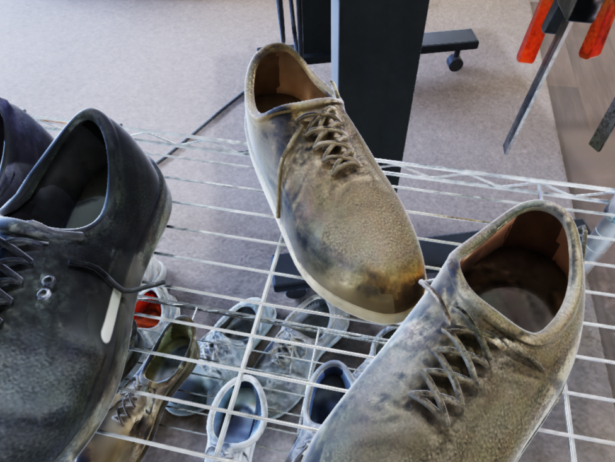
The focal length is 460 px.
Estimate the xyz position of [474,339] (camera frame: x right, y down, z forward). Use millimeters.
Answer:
(96, 63, 260)

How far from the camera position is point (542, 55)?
156.5cm

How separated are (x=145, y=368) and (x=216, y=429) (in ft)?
0.472

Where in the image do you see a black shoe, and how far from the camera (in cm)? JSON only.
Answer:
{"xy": [34, 340], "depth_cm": 29.5}

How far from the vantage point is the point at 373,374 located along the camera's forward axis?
28.1 centimetres

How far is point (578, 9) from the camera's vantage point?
1.254ft

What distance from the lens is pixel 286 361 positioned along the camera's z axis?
0.867m

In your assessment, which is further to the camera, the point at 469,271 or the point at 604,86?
the point at 604,86

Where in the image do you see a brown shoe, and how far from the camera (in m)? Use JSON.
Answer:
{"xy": [486, 399], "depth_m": 0.258}

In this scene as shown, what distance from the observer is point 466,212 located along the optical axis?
1161 millimetres

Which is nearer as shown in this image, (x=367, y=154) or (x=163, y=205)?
(x=367, y=154)

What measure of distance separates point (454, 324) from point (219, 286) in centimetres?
86.1

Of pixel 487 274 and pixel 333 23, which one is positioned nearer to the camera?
pixel 487 274

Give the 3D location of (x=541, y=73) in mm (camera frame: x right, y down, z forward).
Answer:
(239, -160, 457)

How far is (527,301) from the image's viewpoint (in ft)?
1.092

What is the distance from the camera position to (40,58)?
1.690 meters

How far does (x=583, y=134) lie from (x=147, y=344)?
130.7cm

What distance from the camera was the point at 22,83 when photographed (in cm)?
160.0

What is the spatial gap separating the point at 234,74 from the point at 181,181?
504mm
